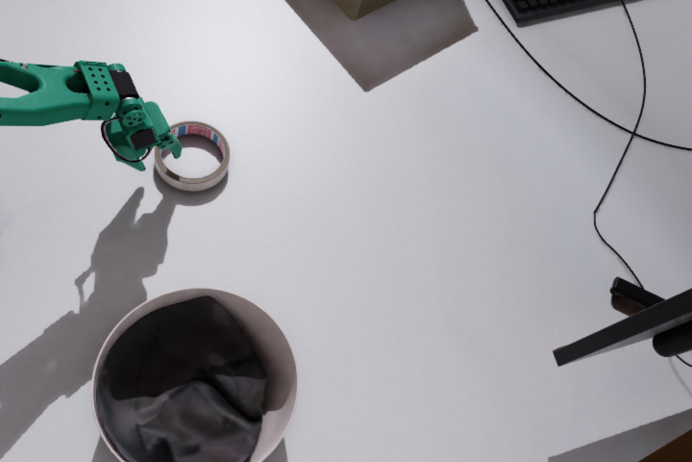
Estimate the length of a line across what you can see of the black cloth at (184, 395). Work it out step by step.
Physical size ≈ 17.5 cm
Endpoints: (109, 441), (256, 353)
Size in the image = √((256 - 109)² + (441 - 353)²) = 171 px
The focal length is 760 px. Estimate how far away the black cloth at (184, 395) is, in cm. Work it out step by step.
Distance from the camera = focal length × physical size / size in the image = 760 × 17.5 / 171 = 77.8 cm
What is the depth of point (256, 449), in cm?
79.3
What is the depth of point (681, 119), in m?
1.174
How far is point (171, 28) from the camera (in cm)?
104.3
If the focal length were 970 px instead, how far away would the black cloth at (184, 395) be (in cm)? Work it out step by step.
Distance from the camera = focal length × physical size / size in the image = 970 × 17.5 / 171 = 99.3 cm
